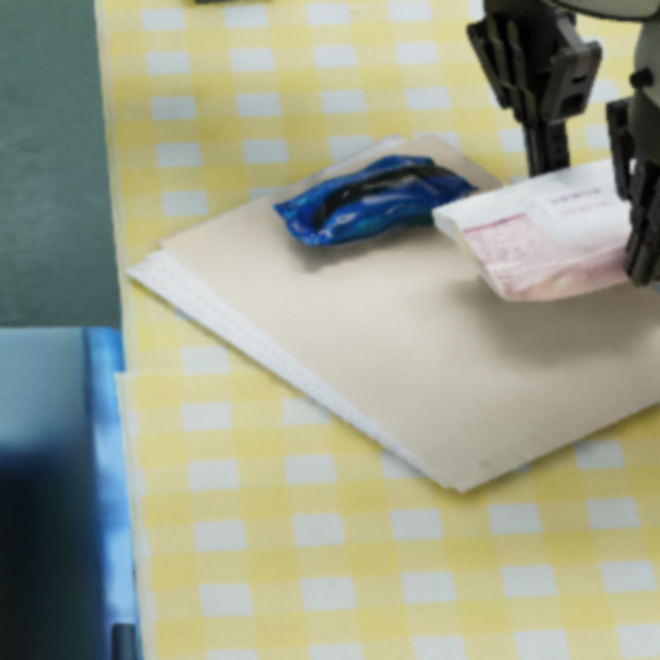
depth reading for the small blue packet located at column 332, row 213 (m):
2.4
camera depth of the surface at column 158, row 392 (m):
2.3
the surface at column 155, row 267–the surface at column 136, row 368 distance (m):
0.1
